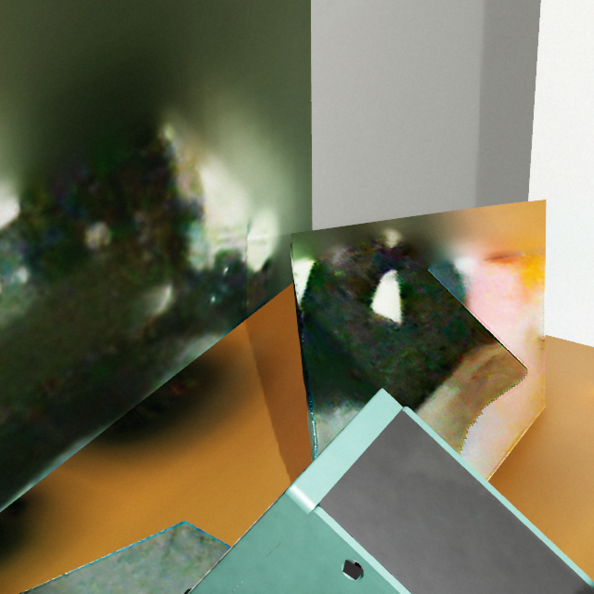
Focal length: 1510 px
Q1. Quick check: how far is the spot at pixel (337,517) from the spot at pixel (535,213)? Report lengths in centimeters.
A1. 50.0 cm

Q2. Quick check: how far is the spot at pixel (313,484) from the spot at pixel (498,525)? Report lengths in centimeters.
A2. 4.5 cm

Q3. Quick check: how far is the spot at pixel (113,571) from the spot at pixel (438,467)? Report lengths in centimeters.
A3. 37.2 cm

